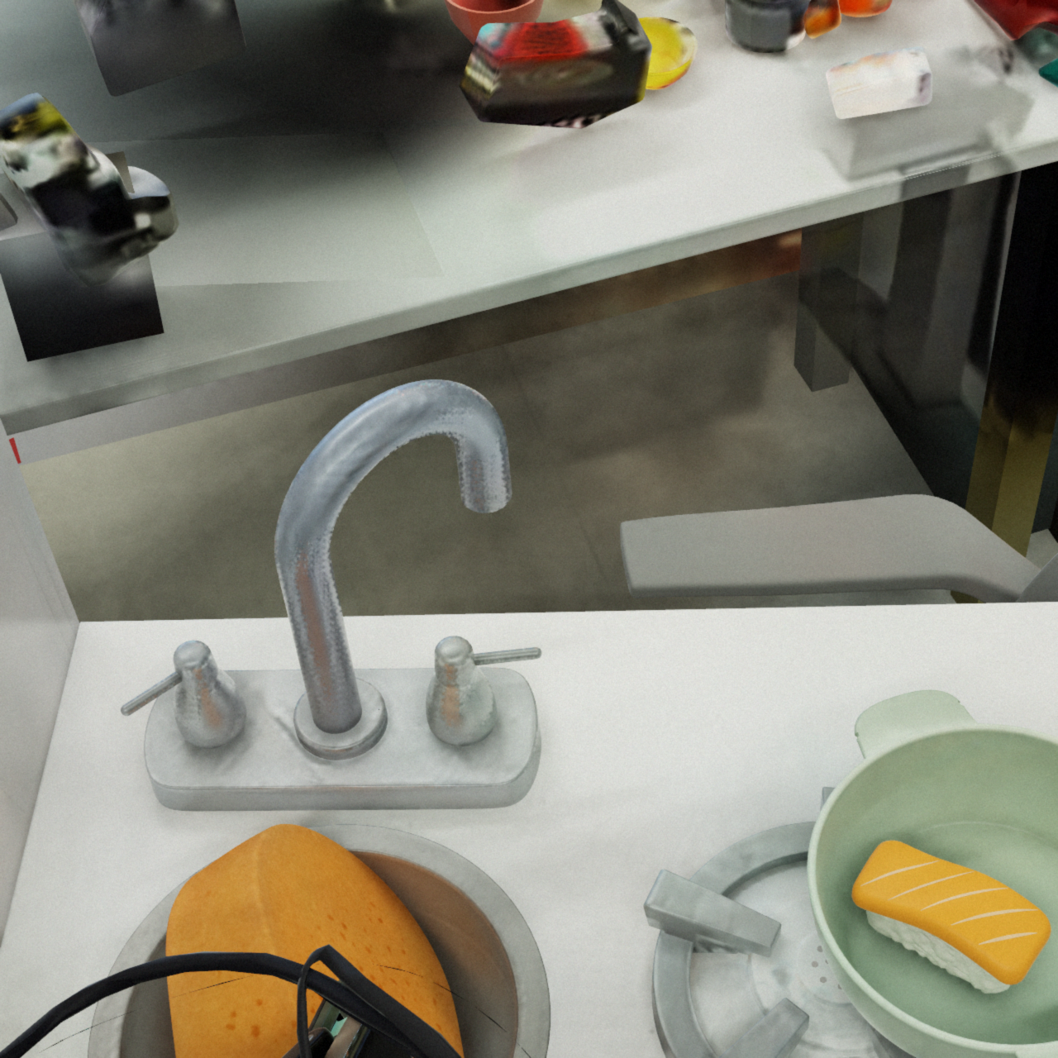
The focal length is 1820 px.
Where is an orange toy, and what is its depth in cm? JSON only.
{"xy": [957, 918], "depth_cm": 58.8}
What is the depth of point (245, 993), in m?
0.609
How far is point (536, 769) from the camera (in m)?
0.715
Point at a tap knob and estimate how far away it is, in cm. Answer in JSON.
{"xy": [215, 725], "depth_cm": 70.0}
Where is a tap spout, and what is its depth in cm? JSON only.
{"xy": [475, 444], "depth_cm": 66.1}
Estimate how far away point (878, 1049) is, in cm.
61.3
